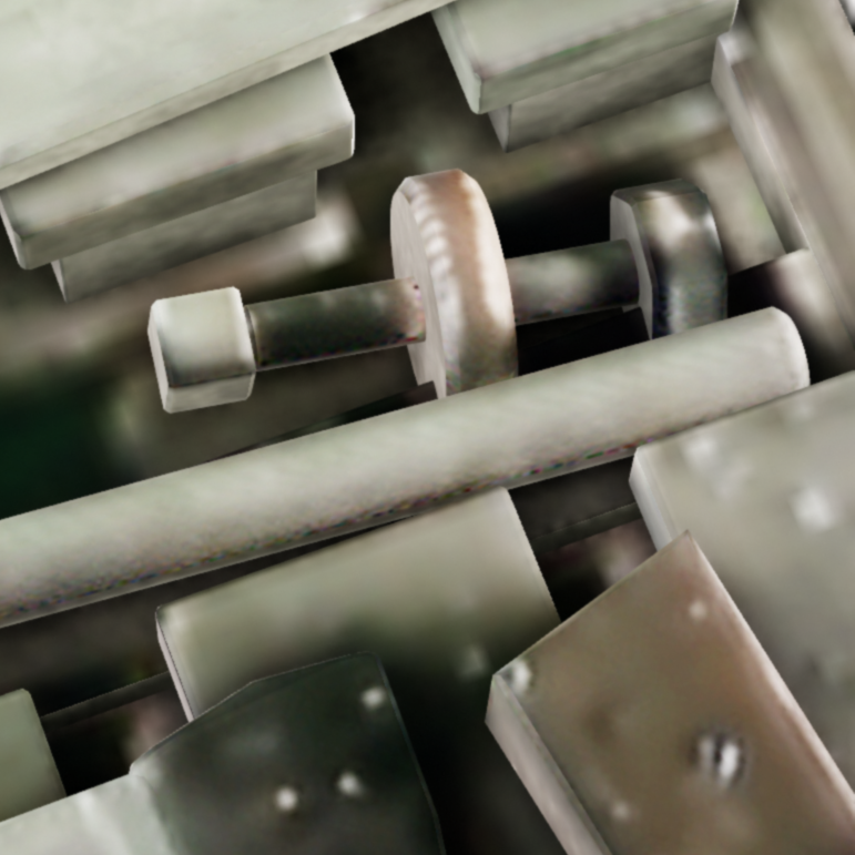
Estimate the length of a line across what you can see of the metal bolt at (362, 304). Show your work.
True size: about 7.3 cm
Opposite edges: (154, 362), (710, 208)
Size in the image = sqrt((710 - 154)^2 + (362 - 208)^2) = 577 px
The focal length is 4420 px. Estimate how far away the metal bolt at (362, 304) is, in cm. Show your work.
Depth = focal length * true size / size in the image = 4420 * 7.3 / 577 = 55.9 cm
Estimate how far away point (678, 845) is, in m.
0.50
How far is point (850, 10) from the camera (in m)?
0.58
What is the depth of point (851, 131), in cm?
57.1
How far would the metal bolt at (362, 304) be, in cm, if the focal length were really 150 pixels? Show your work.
Depth = focal length * true size / size in the image = 150 * 7.3 / 577 = 1.9 cm
